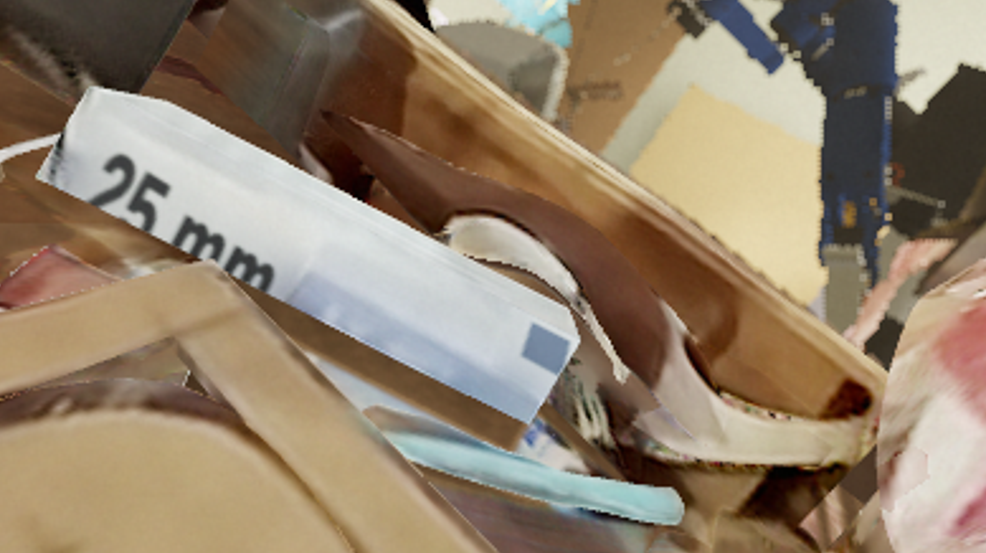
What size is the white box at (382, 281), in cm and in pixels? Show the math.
Actual span ≈ 12.2 cm
Opposite edges: (68, 122), (562, 372)
Apparent span = √((562 − 68)² + (372 − 122)²) = 554 px
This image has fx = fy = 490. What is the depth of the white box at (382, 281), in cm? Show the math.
Depth = focal length × actual span / apparent span = 490 × 12.2 / 554 = 10.8 cm
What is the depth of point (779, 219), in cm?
16.7
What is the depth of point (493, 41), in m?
0.223
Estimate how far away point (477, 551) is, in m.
0.083
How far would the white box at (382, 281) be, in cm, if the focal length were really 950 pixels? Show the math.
Depth = focal length × actual span / apparent span = 950 × 12.2 / 554 = 20.9 cm
